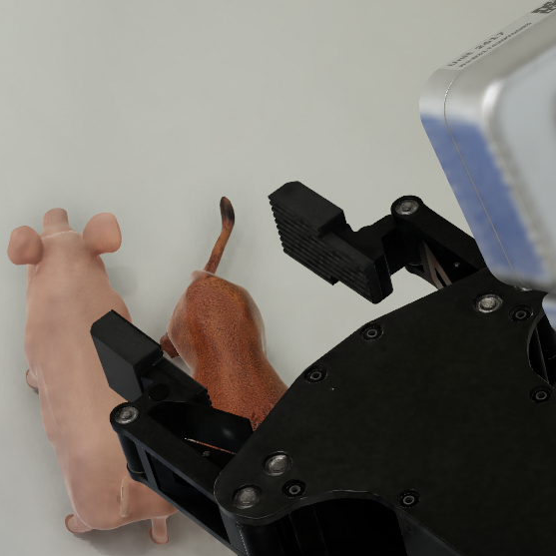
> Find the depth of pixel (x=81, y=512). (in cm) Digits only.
78.5
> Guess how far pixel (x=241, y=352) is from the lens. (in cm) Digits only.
79.0
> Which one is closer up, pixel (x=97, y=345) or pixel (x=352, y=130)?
pixel (x=97, y=345)
